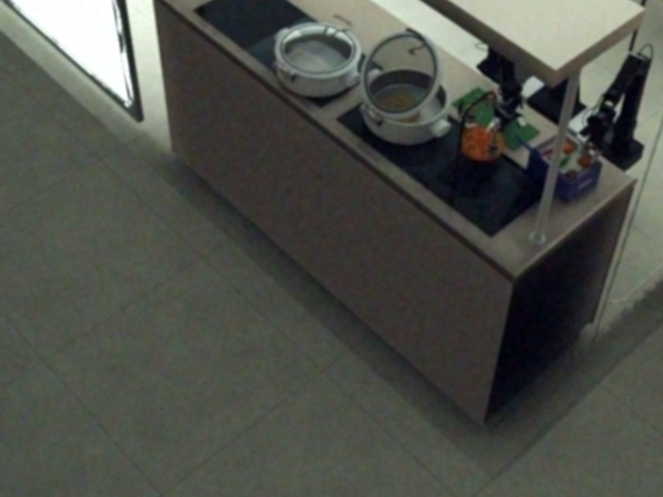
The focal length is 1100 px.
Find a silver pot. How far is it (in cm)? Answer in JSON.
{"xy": [318, 48], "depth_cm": 424.7}
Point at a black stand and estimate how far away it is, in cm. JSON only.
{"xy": [472, 173], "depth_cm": 400.9}
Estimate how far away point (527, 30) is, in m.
3.104
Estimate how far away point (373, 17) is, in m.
4.627
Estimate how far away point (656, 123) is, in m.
5.664
